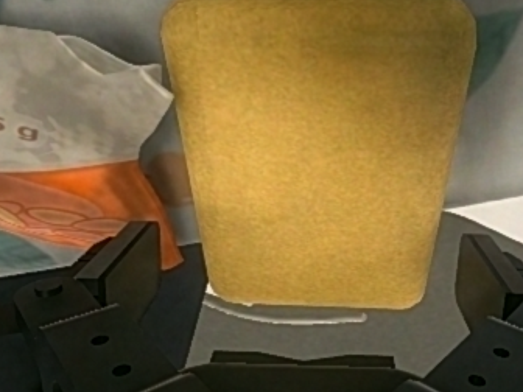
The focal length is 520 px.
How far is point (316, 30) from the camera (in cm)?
11.5
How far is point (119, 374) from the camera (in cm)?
7.4
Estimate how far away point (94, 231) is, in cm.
16.2
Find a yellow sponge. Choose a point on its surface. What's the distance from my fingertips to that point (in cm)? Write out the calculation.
Where the fingertips would meet: at (311, 250), depth ≈ 15.5 cm
Yellow sponge: at (344, 140), depth ≈ 13.0 cm
Forward = object depth - fingertip depth = 13.0 - 15.5 = -2.5 cm
Right of the fingertips ≈ 1.0 cm
Down from the fingertips ≈ -3.2 cm
Total distance = sqrt(forward^2 + right^2 + down^2) = sqrt((-2.5)^2 + 1.0^2 + (-3.2)^2) = 4.2 cm
